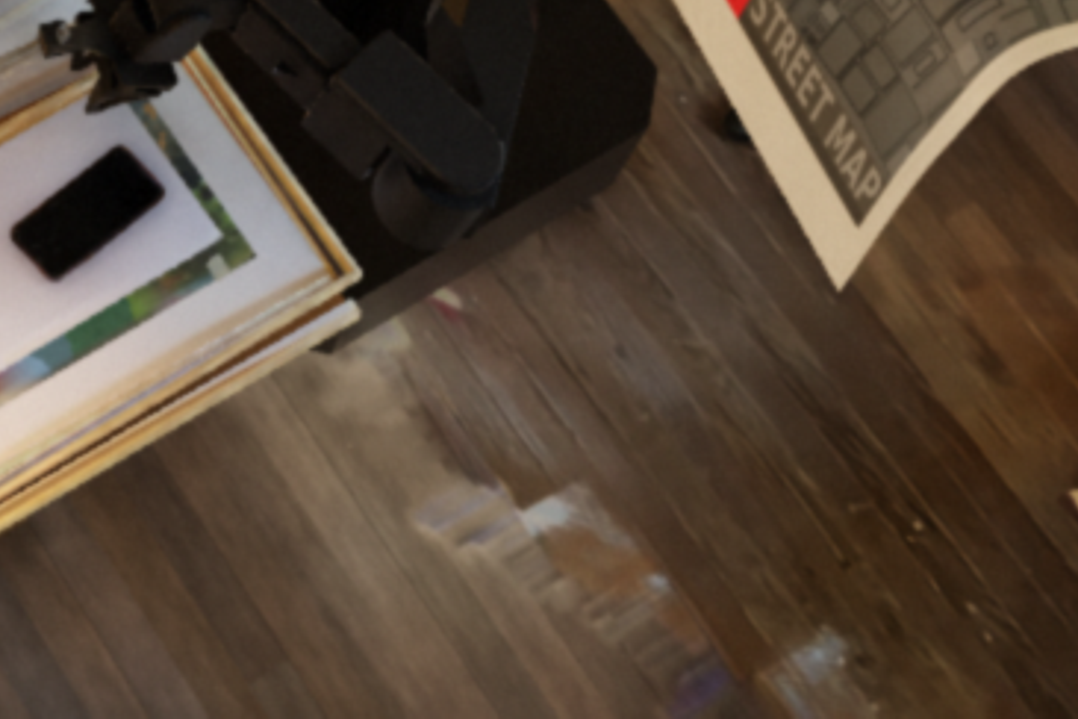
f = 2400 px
### How wide does the hand have to open to take the black smartphone? Report lengths in cm. A rough figure will do. Answer in a sentence.
In reality, the black smartphone is 7cm wide.

### How much does the black smartphone measure along its longest side? Report lengths in cm. A rough figure will do. Answer in a sentence.
The estimate for the length of the black smartphone is 15cm.

### At what distance from the camera does the black smartphone appear? Report lengths in cm. A rough figure will do. Answer in a sentence.
The camera's distance to the black smartphone comes out to 239cm.

